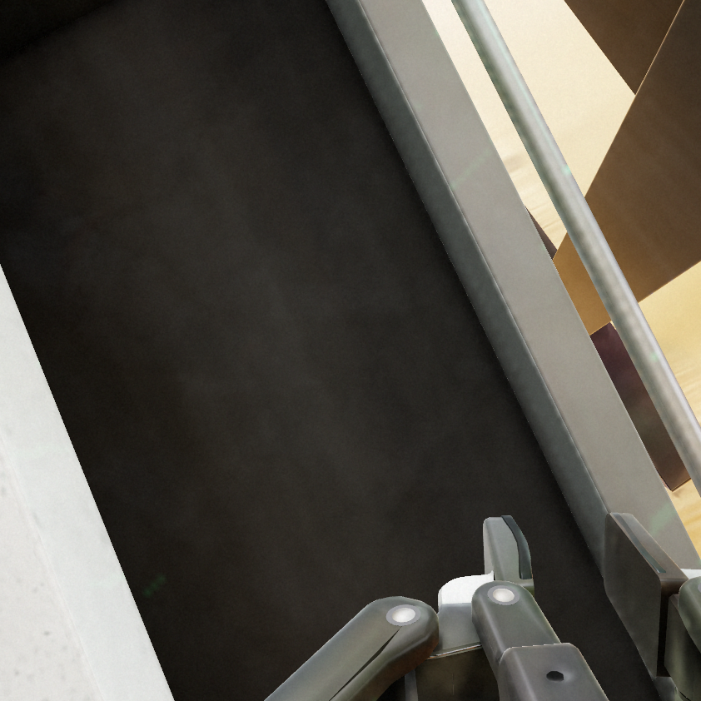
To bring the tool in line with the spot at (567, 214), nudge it right.
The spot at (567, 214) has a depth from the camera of 0.279 metres.
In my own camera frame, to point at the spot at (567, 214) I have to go up.
